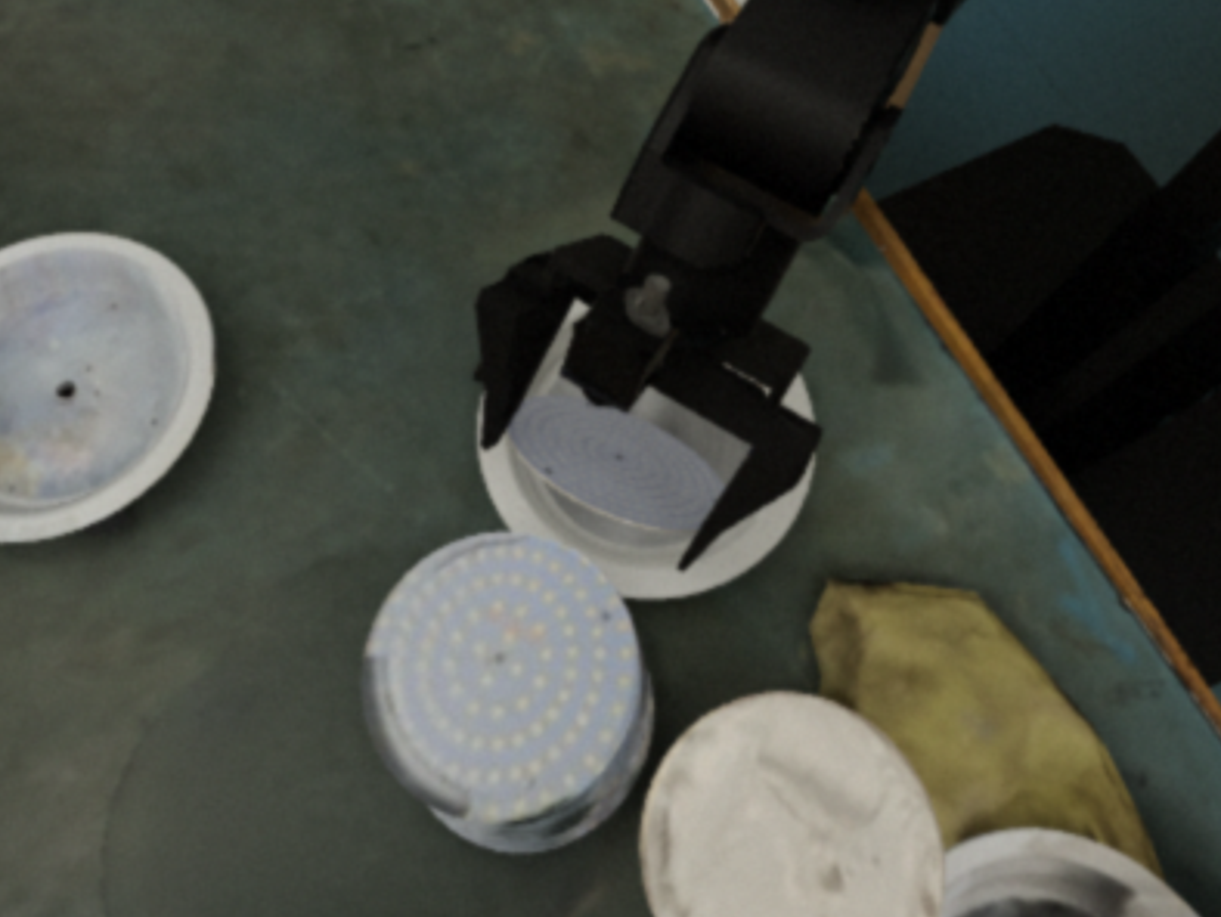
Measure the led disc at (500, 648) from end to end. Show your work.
Actual size ≈ 10.9 cm
Edges: (500, 532), (500, 823)
Apparent size = 823 − 532 = 291 px
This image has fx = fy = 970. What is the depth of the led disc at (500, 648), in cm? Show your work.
Distance = focal length × actual size ÷ apparent size = 970 × 10.9 ÷ 291 = 36.3 cm
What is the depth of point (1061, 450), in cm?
98.4
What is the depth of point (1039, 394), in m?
1.058
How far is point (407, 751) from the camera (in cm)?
37.5
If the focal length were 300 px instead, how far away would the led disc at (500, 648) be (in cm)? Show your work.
Distance = focal length × actual size ÷ apparent size = 300 × 10.9 ÷ 291 = 11.2 cm
